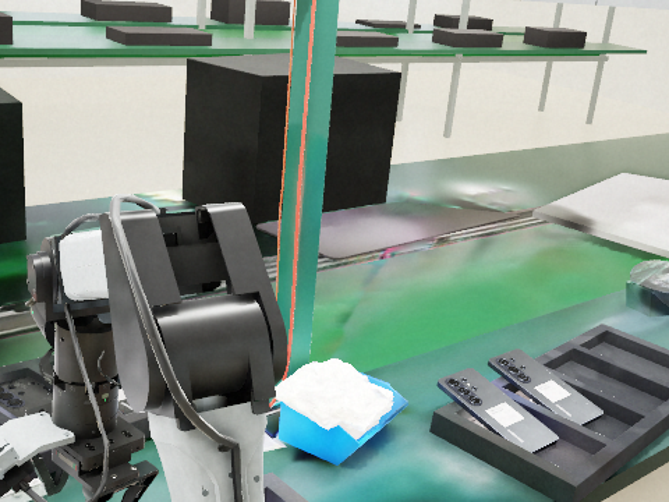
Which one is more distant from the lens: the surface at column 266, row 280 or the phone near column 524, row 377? phone near column 524, row 377
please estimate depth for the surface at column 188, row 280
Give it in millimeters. 564
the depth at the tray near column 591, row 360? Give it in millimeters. 1376
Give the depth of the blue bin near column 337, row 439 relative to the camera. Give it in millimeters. 1068
